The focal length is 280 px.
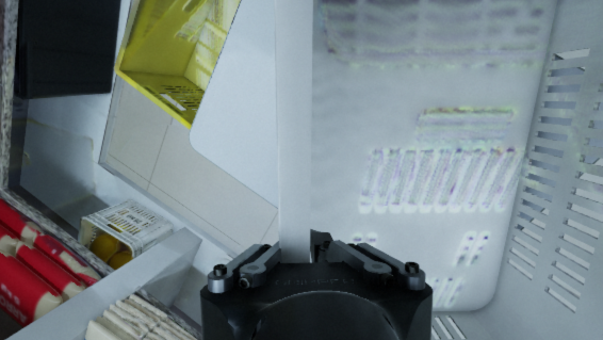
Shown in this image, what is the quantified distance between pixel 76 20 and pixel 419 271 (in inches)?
67.91

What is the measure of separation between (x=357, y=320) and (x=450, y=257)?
1.564 feet

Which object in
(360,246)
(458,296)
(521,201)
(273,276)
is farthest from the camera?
(458,296)

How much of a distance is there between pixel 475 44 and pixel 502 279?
14.80 inches

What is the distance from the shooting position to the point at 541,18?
15.43 inches

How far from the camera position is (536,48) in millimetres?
401

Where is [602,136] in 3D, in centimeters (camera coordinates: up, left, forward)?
(3.7, -33.8, 33.3)

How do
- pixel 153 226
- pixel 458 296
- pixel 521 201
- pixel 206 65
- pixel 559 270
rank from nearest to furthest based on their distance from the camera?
1. pixel 559 270
2. pixel 521 201
3. pixel 458 296
4. pixel 206 65
5. pixel 153 226

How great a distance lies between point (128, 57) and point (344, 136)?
78.8cm

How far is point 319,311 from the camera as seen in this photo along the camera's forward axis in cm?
7.6

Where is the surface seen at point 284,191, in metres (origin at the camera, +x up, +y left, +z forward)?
(-0.010, 0.008, 0.133)

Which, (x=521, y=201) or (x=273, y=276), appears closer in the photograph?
(x=273, y=276)

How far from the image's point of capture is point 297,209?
13.5cm

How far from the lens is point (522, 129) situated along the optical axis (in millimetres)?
428

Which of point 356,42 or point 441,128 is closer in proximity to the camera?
point 356,42

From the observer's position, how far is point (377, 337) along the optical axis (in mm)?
70

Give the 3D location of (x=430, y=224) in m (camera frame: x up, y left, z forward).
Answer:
(-0.087, -0.206, 0.460)

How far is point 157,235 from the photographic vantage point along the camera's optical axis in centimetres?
156.4

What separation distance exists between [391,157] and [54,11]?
5.034ft

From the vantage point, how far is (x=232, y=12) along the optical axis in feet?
3.279

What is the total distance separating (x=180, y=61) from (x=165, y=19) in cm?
18.5

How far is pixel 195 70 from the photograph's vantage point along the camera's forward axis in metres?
1.095

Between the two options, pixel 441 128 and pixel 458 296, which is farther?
pixel 458 296
